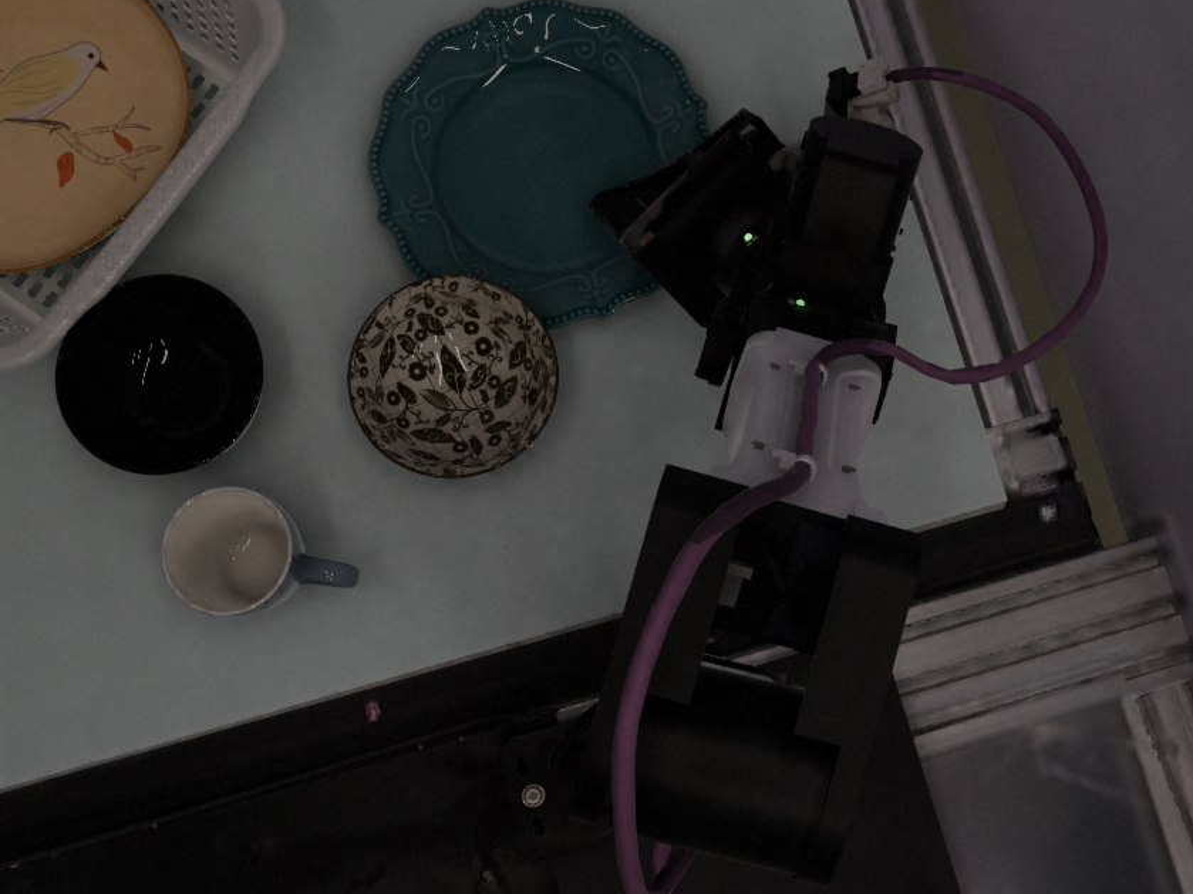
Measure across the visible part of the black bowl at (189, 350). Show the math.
Actual size ≈ 11.2 cm
Edge pixels: (55, 374), (263, 374)
Size in the image = 263 - 55 = 208 px
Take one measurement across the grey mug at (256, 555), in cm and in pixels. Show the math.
Actual size ≈ 6.8 cm
Edge pixels: (238, 486), (271, 608)
Size in the image = √((271 - 238)² + (608 - 486)²) = 126 px
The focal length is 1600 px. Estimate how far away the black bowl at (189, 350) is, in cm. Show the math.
Depth = focal length · actual size / size in the image = 1600 · 11.2 / 208 = 86.2 cm
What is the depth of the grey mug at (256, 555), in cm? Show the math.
Depth = focal length · actual size / size in the image = 1600 · 6.8 / 126 = 86.3 cm
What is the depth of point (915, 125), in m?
1.025
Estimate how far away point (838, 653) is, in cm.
52.5
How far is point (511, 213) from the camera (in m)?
0.973
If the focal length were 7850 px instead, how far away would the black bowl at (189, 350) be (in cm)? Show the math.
Depth = focal length · actual size / size in the image = 7850 · 11.2 / 208 = 422.7 cm
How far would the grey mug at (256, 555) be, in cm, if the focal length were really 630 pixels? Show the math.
Depth = focal length · actual size / size in the image = 630 · 6.8 / 126 = 34.0 cm
